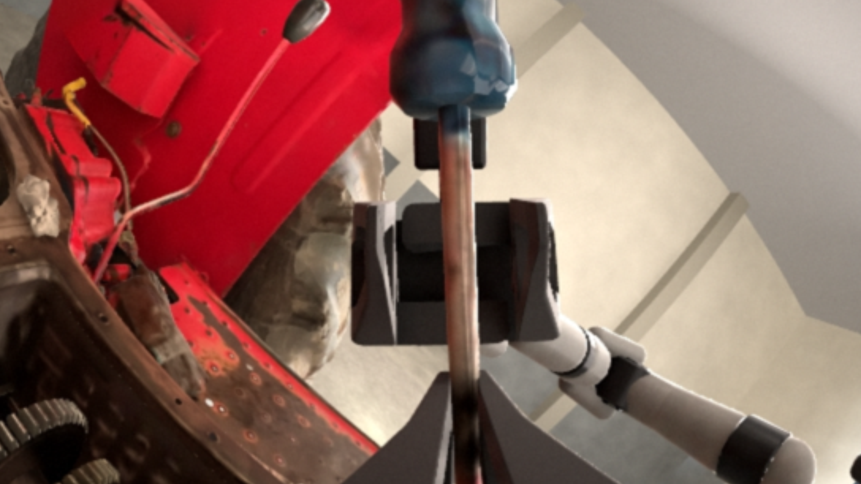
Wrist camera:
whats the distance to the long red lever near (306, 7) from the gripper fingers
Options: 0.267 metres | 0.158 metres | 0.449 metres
0.449 metres
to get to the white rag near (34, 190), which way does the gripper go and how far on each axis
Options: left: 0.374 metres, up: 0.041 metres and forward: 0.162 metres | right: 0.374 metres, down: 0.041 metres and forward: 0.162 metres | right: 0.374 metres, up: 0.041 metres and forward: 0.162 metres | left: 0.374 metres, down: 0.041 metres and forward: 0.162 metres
left: 0.374 metres, up: 0.041 metres and forward: 0.162 metres
